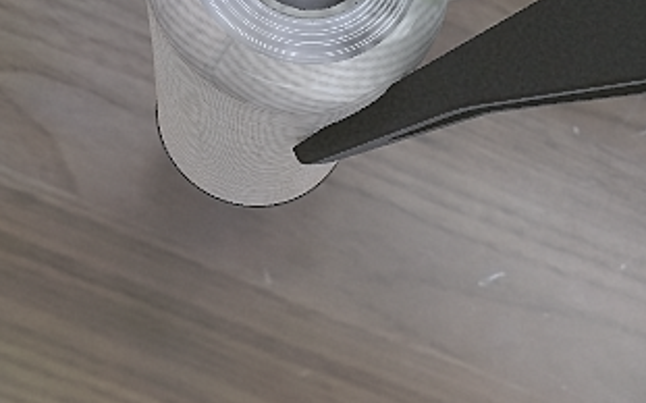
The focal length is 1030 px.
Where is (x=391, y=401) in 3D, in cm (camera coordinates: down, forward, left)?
(5.8, 29.4, -2.0)

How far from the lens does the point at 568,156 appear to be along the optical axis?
0.316 meters

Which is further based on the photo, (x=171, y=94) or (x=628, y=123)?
(x=628, y=123)

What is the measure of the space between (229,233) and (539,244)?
0.093 m

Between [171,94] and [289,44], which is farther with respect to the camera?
[171,94]

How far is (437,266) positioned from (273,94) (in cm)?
15.6

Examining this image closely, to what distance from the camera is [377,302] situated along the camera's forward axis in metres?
0.299

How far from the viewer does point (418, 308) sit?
300 millimetres

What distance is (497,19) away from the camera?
0.321 m

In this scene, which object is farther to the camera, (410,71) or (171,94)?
(171,94)

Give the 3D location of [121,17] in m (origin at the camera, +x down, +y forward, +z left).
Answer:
(-0.053, 0.304, 0.057)

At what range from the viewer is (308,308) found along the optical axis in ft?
0.971

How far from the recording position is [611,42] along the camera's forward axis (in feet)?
0.453

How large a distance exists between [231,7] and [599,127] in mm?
192

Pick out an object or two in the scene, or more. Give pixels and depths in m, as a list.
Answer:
- white string spool (268, 46): 0.155 m

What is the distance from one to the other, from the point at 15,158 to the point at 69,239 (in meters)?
0.027

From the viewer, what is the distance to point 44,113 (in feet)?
0.971

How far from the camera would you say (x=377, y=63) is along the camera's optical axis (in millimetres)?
158
